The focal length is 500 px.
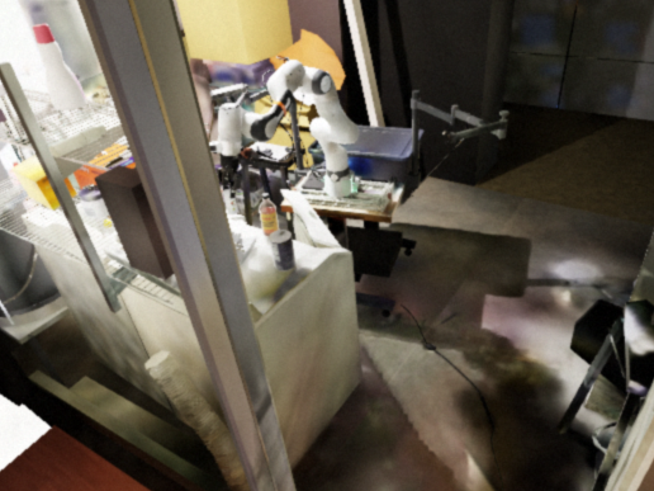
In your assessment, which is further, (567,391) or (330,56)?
(330,56)

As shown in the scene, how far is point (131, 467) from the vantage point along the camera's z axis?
2.31 metres

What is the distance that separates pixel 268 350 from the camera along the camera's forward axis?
1.80m

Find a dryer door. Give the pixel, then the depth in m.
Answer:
(311, 229), 2.195 m

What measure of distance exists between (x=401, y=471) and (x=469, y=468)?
0.30 metres

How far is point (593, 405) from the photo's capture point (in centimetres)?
228.6

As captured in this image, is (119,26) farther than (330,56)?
No

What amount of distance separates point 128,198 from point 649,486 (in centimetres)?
100.4

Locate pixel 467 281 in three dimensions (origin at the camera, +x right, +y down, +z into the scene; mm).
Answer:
(895, 228, 3174)

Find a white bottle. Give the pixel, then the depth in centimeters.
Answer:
(57, 89), 148.1 centimeters

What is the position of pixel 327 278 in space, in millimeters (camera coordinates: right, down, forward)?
(3, 134, 2015)

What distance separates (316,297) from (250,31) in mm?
2286

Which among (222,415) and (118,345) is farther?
(118,345)

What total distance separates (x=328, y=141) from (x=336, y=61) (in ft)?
4.28

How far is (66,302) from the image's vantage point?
261.3 cm

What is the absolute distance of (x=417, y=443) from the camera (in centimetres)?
226.2

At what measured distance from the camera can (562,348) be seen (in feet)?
8.66

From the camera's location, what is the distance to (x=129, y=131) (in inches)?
29.84

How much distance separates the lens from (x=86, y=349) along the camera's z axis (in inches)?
118.11
